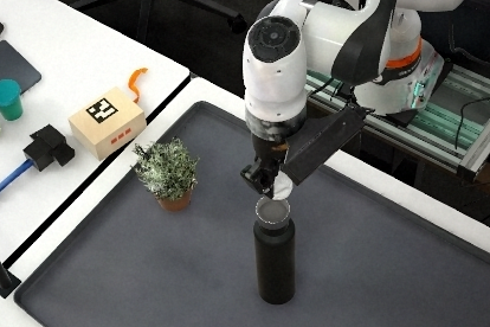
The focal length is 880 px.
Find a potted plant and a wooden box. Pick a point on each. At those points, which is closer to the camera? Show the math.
Potted plant: at (165, 177), depth ≈ 172.1 cm
Wooden box: at (115, 121), depth ≈ 192.2 cm
Depths: 172.1 < 192.2
Closer to the camera: potted plant
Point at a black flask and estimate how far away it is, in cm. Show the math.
Location: (275, 288)
Edges: (255, 261), (295, 261)
Size in the image = 295 − 255 = 40 px
Actual size ≈ 7.0 cm
Distance from the camera = focal length × actual size ÷ size in the image = 880 × 7.0 ÷ 40 = 154.0 cm
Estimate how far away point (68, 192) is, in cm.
189.9
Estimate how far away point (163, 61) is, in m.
2.10
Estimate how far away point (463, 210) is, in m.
2.61
